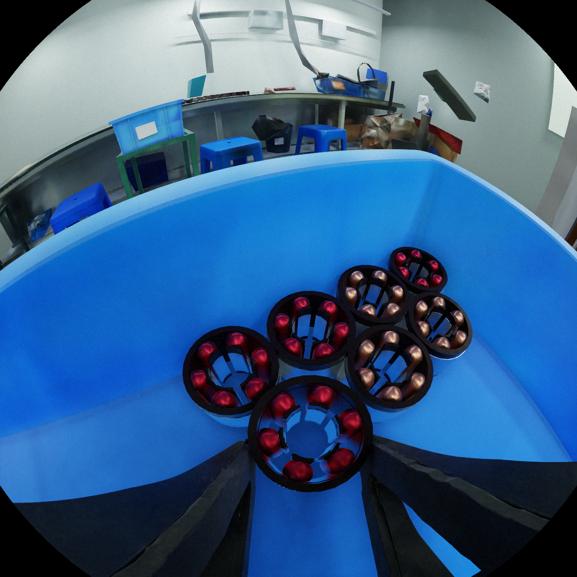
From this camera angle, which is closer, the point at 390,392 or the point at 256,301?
the point at 390,392

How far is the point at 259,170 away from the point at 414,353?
85 millimetres

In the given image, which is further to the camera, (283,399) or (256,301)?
(256,301)

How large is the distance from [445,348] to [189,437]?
112 mm

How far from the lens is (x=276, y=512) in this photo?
0.061 metres

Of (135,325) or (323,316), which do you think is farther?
(323,316)

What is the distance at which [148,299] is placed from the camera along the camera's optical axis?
2.70 inches

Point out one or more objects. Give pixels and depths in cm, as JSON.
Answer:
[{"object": "black rimmed cylinder", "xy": [354, 423], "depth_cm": 5.7}, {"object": "bin", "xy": [131, 137], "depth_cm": 69.2}]

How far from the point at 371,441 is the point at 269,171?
83 mm

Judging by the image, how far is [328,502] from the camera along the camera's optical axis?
64mm

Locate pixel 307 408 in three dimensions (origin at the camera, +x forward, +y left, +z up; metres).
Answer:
(0.066, -0.006, -0.036)

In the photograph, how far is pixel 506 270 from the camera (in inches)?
3.31

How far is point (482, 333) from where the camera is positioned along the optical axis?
10.7cm

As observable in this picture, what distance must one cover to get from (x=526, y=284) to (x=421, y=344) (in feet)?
0.218

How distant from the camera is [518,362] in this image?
8.5 cm

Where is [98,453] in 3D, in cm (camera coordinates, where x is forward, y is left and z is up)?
(6.7, 8.6, -7.5)

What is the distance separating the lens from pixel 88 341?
63 mm

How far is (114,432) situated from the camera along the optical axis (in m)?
0.076
